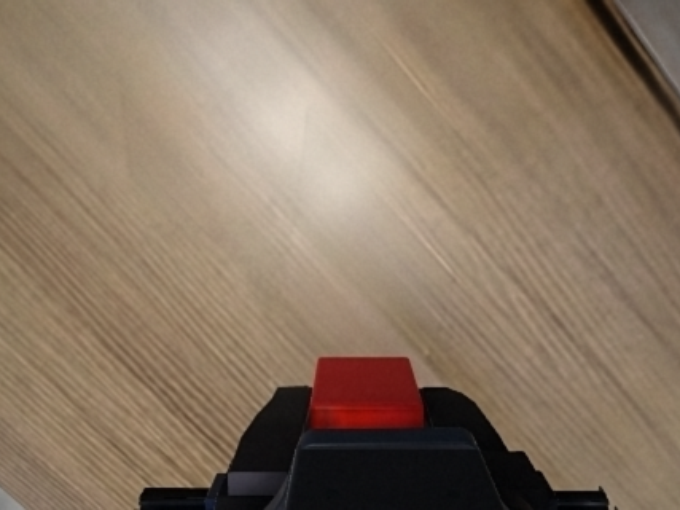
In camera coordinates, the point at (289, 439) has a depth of 0.105m.
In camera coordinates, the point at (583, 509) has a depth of 0.103m.
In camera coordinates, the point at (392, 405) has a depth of 0.124m.
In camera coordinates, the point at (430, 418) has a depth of 0.122m.
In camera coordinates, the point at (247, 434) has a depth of 0.107m.
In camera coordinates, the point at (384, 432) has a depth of 0.075m.
